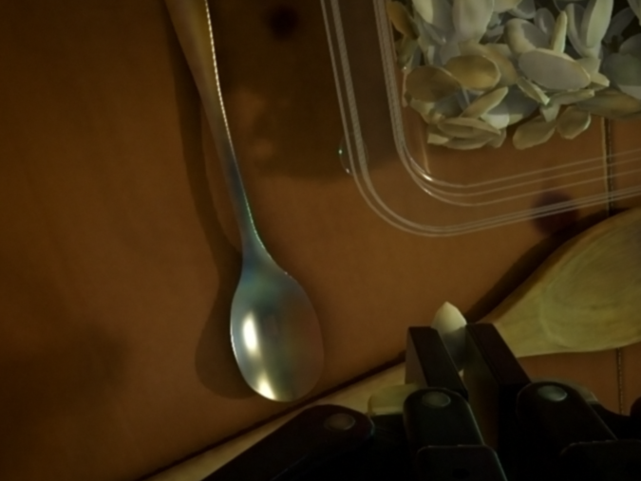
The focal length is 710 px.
**How far from the camera would you say the metal spoon near (271, 302) is? In cm, please. A rough figure will do. Leave out the unit.**
26

**How far from the camera would you say pixel (451, 31) is? In cm, please. A rough figure will do. Leave out the unit.**
19

**How far from the camera would you say pixel (155, 55) is? In cm, please. A rough figure will do. Leave out the unit.**
23

**How far from the camera would you say pixel (16, 242) is? In cm, please. A rough figure will do. Leave out the unit.**
25

**How far from the camera would you say pixel (211, 172) is? In cm, please. A rough figure will do. Leave out the unit.**
24

**How far from the camera would you say pixel (635, 101) is? In cm, please. A rough figure will do. Leave out the unit.**
19

**Does the camera see pixel (472, 383) at a greater distance than pixel (367, 311)? Answer yes or no.**
no

